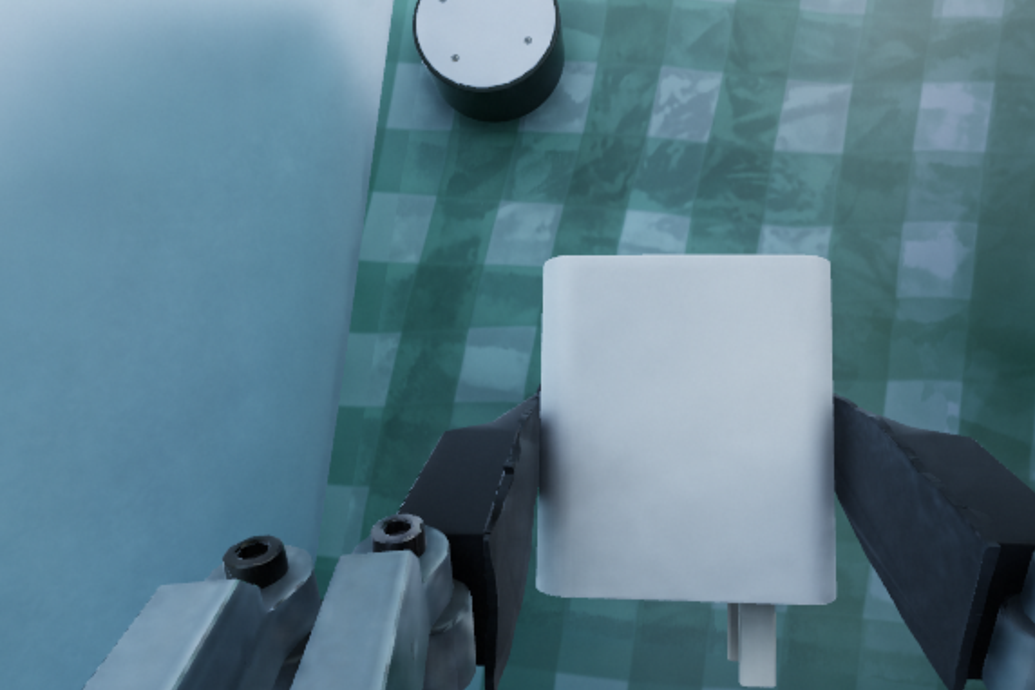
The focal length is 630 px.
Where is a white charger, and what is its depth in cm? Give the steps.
Location: (659, 375)
Edge pixels: (685, 255), (685, 601)
Apparent size = 601 - 255 = 346 px
Physical size ≈ 5.9 cm
Depth = focal length * physical size / apparent size = 630 * 5.9 / 346 = 10.7 cm
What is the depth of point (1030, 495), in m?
0.075
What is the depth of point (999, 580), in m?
0.068
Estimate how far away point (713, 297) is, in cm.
10.9
